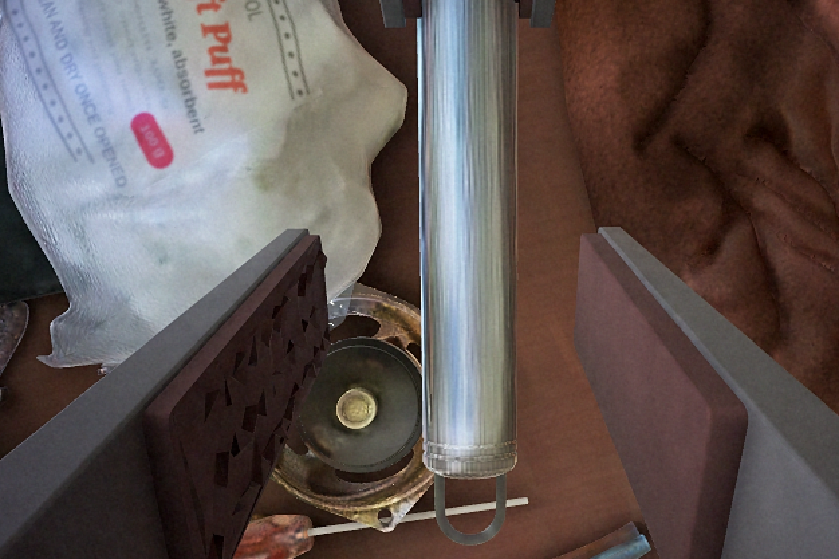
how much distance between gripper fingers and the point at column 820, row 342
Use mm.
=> 177
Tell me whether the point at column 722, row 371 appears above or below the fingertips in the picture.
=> below
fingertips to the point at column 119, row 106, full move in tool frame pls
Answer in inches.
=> left by 4.2, up by 0.9 and forward by 4.4
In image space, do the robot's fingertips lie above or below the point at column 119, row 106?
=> below
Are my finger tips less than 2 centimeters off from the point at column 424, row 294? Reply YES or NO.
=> YES
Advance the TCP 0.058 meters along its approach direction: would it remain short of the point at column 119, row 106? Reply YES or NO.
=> YES
